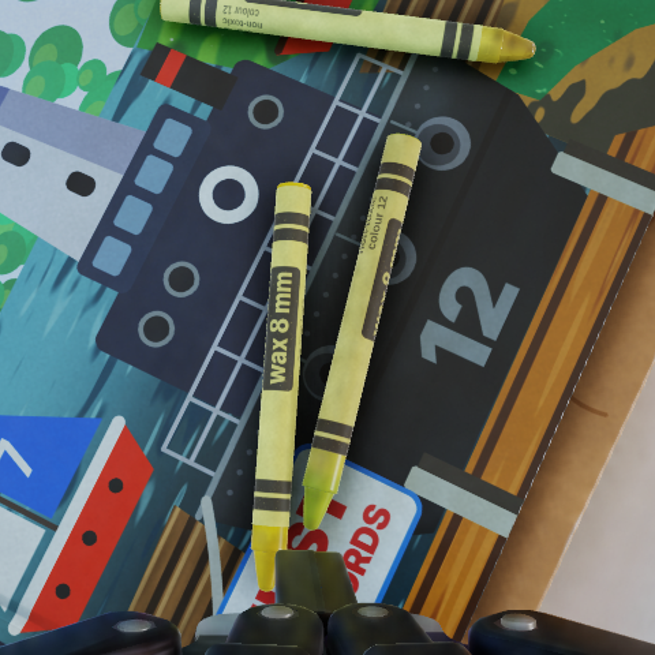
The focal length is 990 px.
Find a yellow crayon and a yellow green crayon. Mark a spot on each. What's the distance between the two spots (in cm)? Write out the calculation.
Yellow crayon: pixel (273, 389), depth ≈ 21.8 cm
Yellow green crayon: pixel (348, 395), depth ≈ 21.6 cm
Difference across the image ≈ 1.6 cm
Depth difference = 21.8 − 21.6 = 0.2 cm
Distance = √(difference across the image² + depth difference²) = √(1.6² + 0.2²) = 1.6 cm
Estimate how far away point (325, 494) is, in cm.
21.4
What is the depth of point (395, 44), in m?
0.230
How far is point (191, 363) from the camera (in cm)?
22.8
